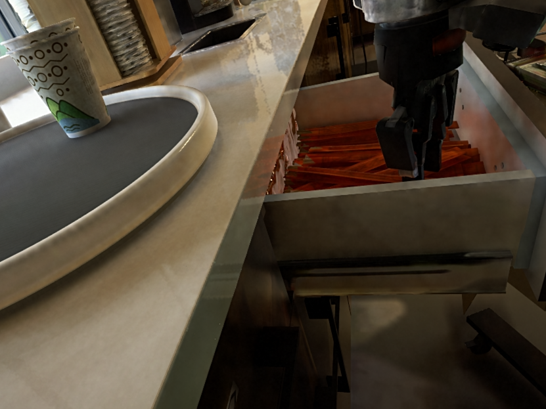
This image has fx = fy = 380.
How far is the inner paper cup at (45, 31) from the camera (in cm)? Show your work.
Actual size: about 7.9 cm
Opposite edges: (5, 46), (74, 22)
Apparent size = sqrt((74 - 5)^2 + (46 - 22)^2) = 73 px
Distance from the camera = focal length * actual size / apparent size = 380 * 7.9 / 73 = 41.1 cm
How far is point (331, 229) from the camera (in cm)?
40.8
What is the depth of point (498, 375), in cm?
94.7
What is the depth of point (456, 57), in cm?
32.5
